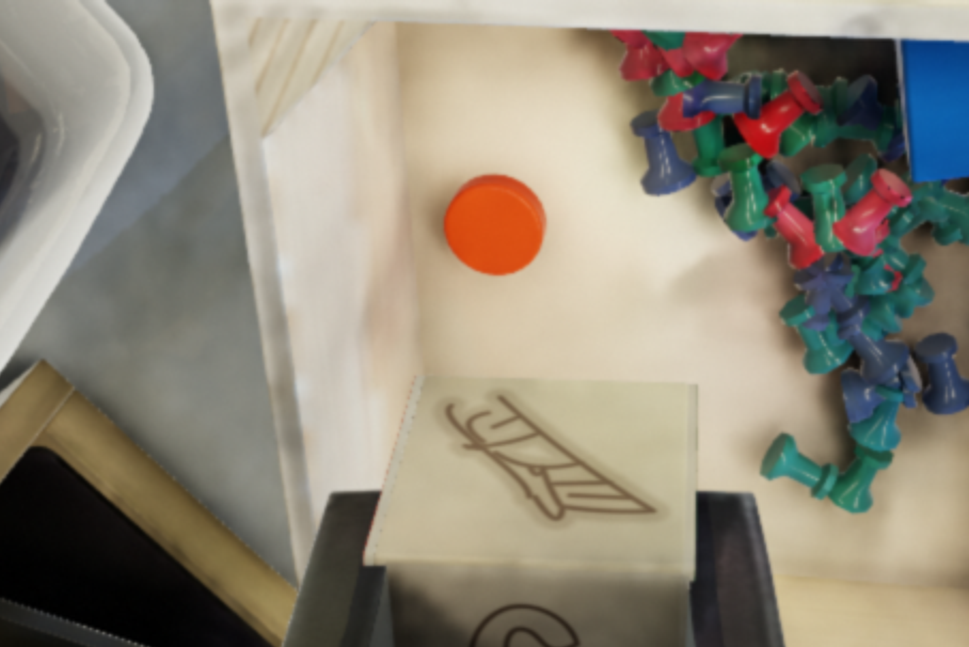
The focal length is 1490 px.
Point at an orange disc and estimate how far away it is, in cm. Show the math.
Position in the image: (504, 218)
Endpoints: (450, 202), (540, 247)
Size in the image = sqrt((540 - 450)**2 + (247 - 202)**2) = 101 px
Real size ~ 1.6 cm
Distance from the camera = focal length * real size / size in the image = 1490 * 1.6 / 101 = 23.6 cm
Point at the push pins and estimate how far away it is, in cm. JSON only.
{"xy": [780, 122], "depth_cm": 21.2}
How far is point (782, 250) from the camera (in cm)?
23.6
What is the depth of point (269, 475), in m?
0.28
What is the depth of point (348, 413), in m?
0.21
